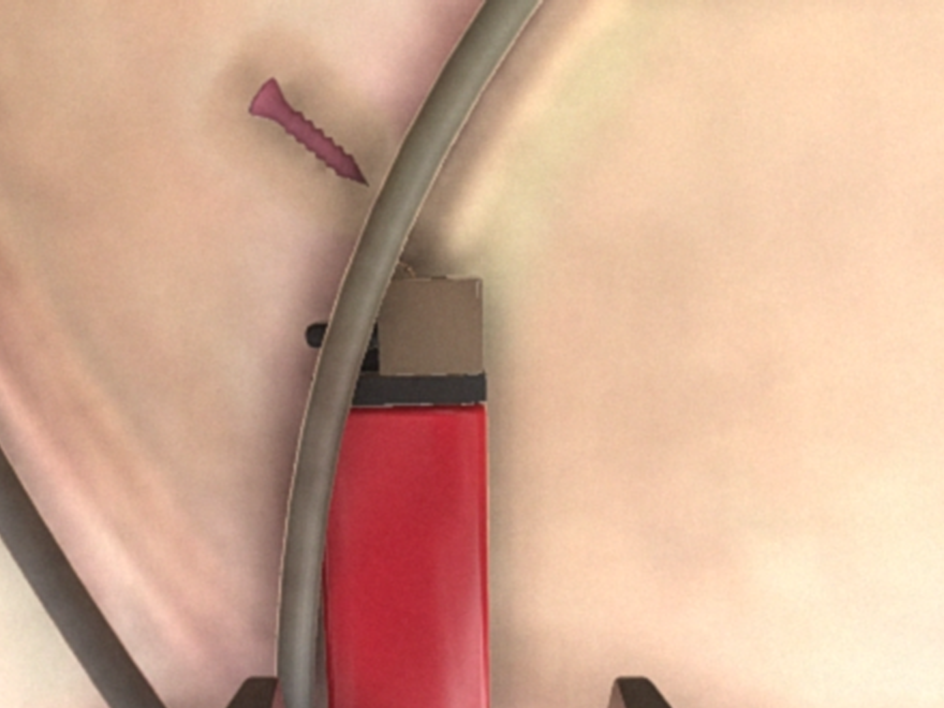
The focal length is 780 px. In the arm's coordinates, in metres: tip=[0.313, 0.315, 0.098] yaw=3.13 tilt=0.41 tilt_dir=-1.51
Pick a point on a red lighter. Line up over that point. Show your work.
Red lighter: at (428, 578)
Spot straight below the gripper: (445, 662)
Error right in the image: about -0.002 m
Error up in the image: about 0.012 m
Image right, in the arm's axes = (cos(yaw), sin(yaw)) = (cos(3.13), sin(3.13)) = (-1.000, 0.012)
Image up, in the arm's axes = (-sin(yaw), cos(yaw)) = (-0.012, -1.000)
Move = error right * image right + error up * image up = -0.002 * (-1.000, 0.012) + 0.012 * (-0.012, -1.000) = (0.002, -0.012) m
Goal = tip + move = (0.313, 0.315) + (0.002, -0.012) = (0.315, 0.303) m
Length of the move = sqrt(0.002^2 + (-0.012)^2) = 0.012 m
Lined up already (within 0.02 m)? 0.012 < 0.02, so yes
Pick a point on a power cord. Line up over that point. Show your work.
Power cord: at (84, 627)
Spot straight below the gripper: (445, 662)
Error right in the image: about -0.046 m
Error up in the image: about 0.008 m
Image right, in the arm's axes = (cos(yaw), sin(yaw)) = (cos(3.13), sin(3.13)) = (-1.000, 0.012)
Image up, in the arm's axes = (-sin(yaw), cos(yaw)) = (-0.012, -1.000)
Move = error right * image right + error up * image up = -0.046 * (-1.000, 0.012) + 0.008 * (-0.012, -1.000) = (0.046, -0.009) m
Goal = tip + move = (0.313, 0.315) + (0.046, -0.009) = (0.359, 0.306) m
Length of the move = sqrt(0.046^2 + (-0.009)^2) = 0.047 m
Lined up already (within 0.02 m)? 0.047 >= 0.02, so no
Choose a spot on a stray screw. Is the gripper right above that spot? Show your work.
Stray screw: at (316, 140)
Spot straight below the gripper: (445, 662)
Error right in the image: about -0.017 m
Error up in the image: about 0.071 m
Image right, in the arm's axes = (cos(yaw), sin(yaw)) = (cos(3.13), sin(3.13)) = (-1.000, 0.012)
Image up, in the arm's axes = (-sin(yaw), cos(yaw)) = (-0.012, -1.000)
Move = error right * image right + error up * image up = -0.017 * (-1.000, 0.012) + 0.071 * (-0.012, -1.000) = (0.016, -0.071) m
Goal = tip + move = (0.313, 0.315) + (0.016, -0.071) = (0.329, 0.244) m
Length of the move = sqrt(0.016^2 + (-0.071)^2) = 0.073 m
Lined up (within 0.02 m)? 0.073 >= 0.02, so no
